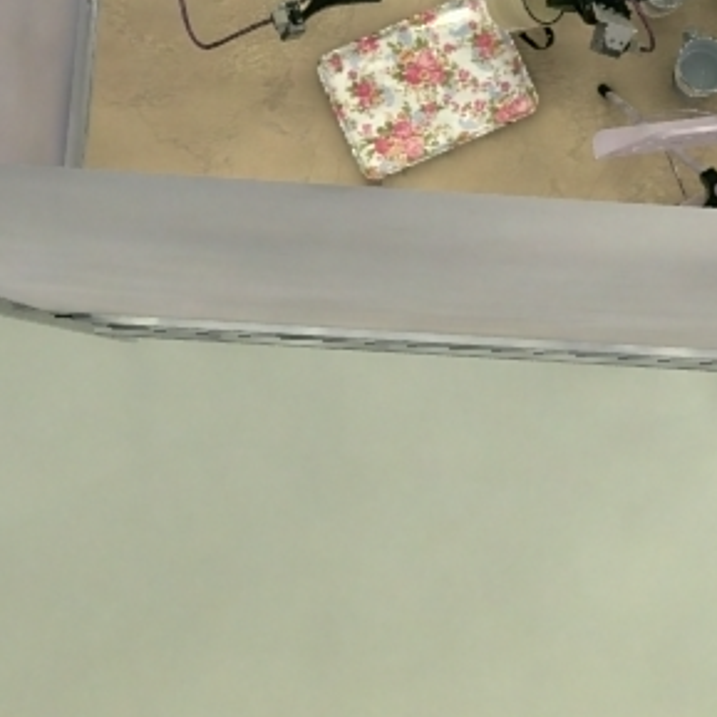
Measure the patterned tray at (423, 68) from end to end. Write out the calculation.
True size ≈ 29.8 cm
Edges: (340, 122), (515, 46)
Size in the image = sqrt((515 - 340)^2 + (122 - 46)^2) = 191 px
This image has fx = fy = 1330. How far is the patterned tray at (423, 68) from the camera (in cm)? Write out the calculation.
Depth = focal length * true size / size in the image = 1330 * 29.8 / 191 = 207.5 cm
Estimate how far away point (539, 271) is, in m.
1.184
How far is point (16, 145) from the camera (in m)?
1.826
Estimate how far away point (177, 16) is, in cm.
208.3
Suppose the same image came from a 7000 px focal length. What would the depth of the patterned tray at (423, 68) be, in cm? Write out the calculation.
Depth = focal length * true size / size in the image = 7000 * 29.8 / 191 = 1092.1 cm
